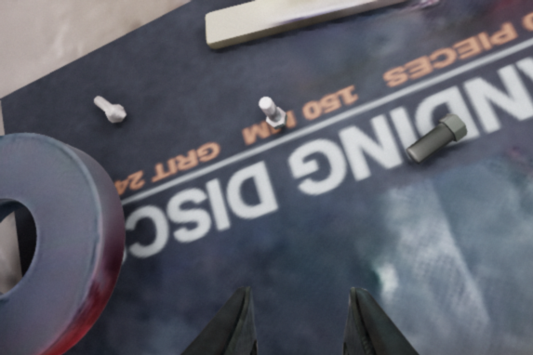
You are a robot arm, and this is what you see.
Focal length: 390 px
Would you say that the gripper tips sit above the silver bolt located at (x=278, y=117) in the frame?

No.

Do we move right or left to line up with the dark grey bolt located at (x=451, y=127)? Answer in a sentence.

The dark grey bolt located at (x=451, y=127) lies to the gripper's right.

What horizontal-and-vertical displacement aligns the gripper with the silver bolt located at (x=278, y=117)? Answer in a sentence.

The alignment correction needed for the silver bolt located at (x=278, y=117) in the tool frame is 9 millimeters left and 15 millimeters up.

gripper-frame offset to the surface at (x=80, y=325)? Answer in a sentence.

In the gripper's frame, the offset from the fingertips to the surface at (x=80, y=325) is 82 millimeters left, 44 millimeters down and 35 millimeters forward.

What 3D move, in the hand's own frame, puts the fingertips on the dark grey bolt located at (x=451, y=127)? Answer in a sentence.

The TCP reaches the dark grey bolt located at (x=451, y=127) after a tool-frame translation of 61 millimeters right, 18 millimeters up and 81 millimeters forward.

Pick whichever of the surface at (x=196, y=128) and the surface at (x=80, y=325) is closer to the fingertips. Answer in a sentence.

Weighing the surface at (x=196, y=128) against the surface at (x=80, y=325), the one closer to the hand is the surface at (x=80, y=325).

